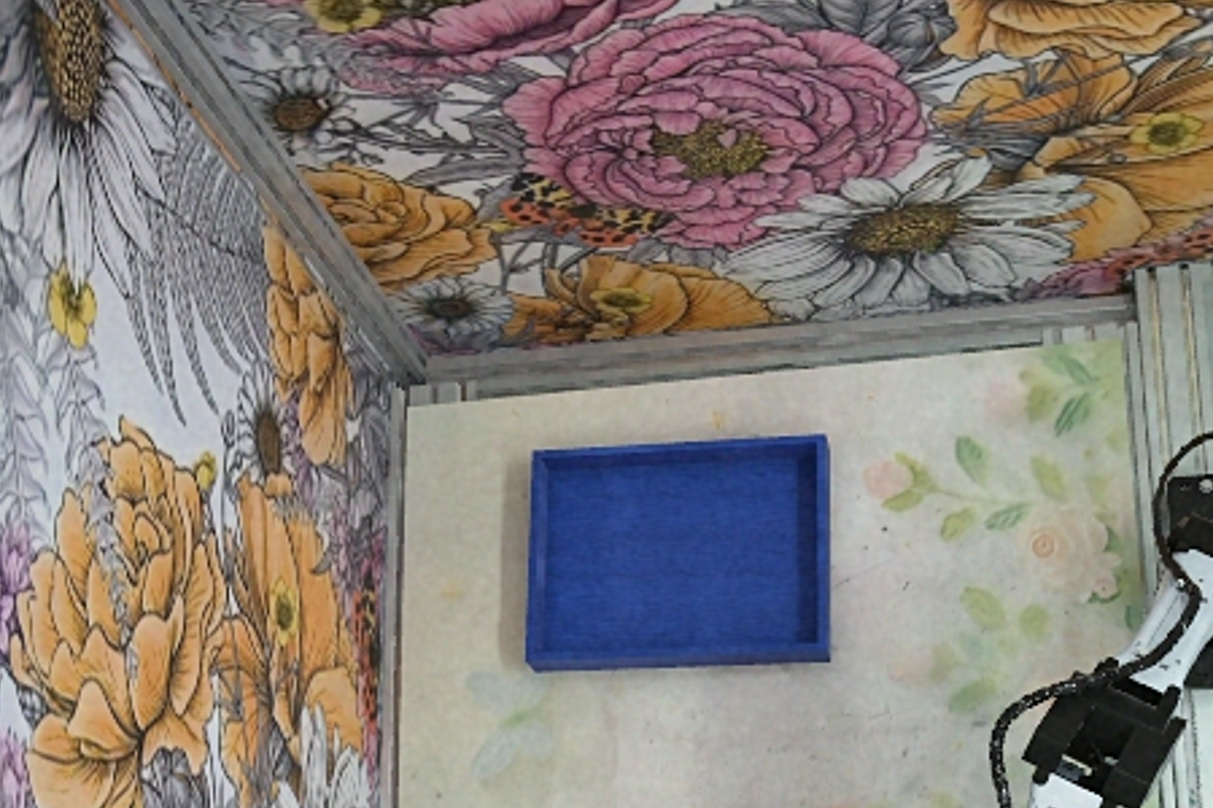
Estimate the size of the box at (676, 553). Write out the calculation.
Real size ≈ 28.8 cm
Endpoints: (528, 558), (829, 548)
Apparent size = sqrt((829 - 528)^2 + (558 - 548)^2) = 301 px
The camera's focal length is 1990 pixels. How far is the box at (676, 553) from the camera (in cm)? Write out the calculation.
Depth = focal length * real size / apparent size = 1990 * 28.8 / 301 = 190.4 cm
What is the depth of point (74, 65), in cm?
136.1
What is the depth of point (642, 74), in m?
1.57
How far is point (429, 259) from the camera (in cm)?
187.2
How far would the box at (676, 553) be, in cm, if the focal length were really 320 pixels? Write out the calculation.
Depth = focal length * real size / apparent size = 320 * 28.8 / 301 = 30.6 cm
